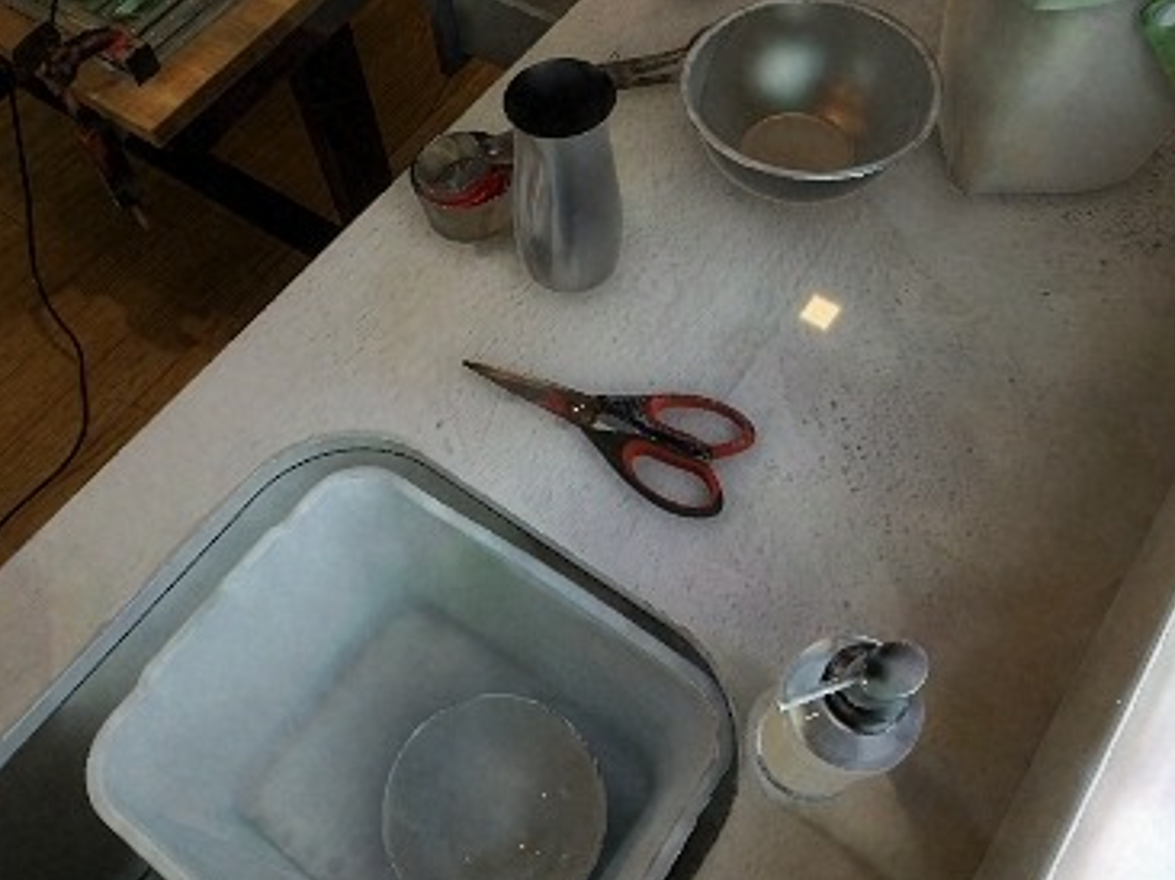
(1) To pick up the tall metal container at (547,142), how wide is it across?
Solution: Around 7.0 cm.
(2) Compare the steel mixing bowl at (826,117) with the white bin: which one is closer to the camera?
Solution: The white bin.
(3) Actual length of the tall metal container at (547,142), please.
Solution: Around 16.6 cm.
